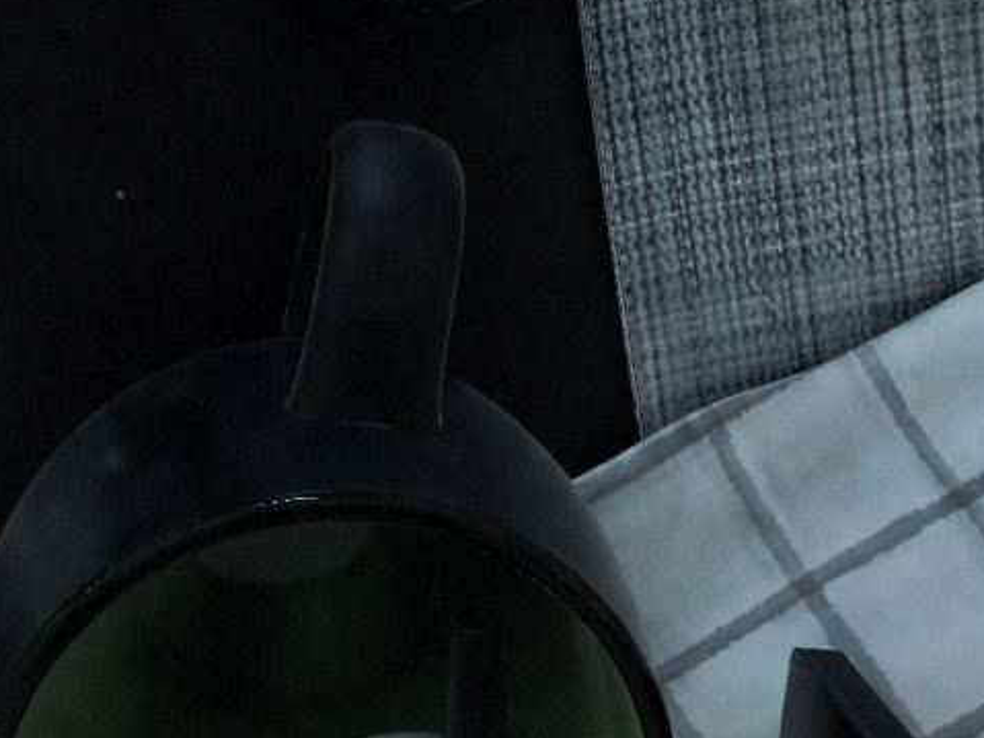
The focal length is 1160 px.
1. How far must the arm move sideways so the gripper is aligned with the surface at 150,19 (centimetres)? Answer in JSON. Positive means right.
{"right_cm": -8.3}
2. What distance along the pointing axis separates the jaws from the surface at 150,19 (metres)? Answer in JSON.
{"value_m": 0.076}
